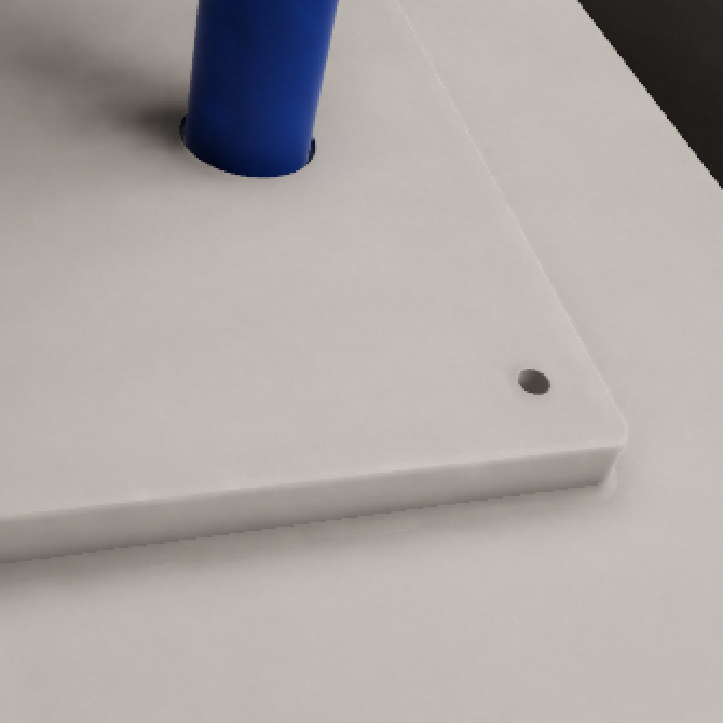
Q1. For this image, determine the depth of the large blue peg at (257, 11). Answer in centimetres.
A1. 11.4

Q2. For this image, determine the depth of pixel (715, 5). Answer in centimetres.
A2. 23.6

Q3. For this image, determine the depth of pixel (566, 197). Answer in centimetres.
A3. 15.4

Q4. For this image, determine the depth of pixel (134, 573). Answer in centimetres.
A4. 9.8

Q5. For this image, determine the depth of pixel (316, 346). Answer in centimetres.
A5. 11.1

Q6. For this image, determine the depth of pixel (63, 454). Answer in centimetres.
A6. 9.6

Q7. If I'm looking through this camera, how far away is pixel (538, 542) (centimetres)?
A7. 10.9

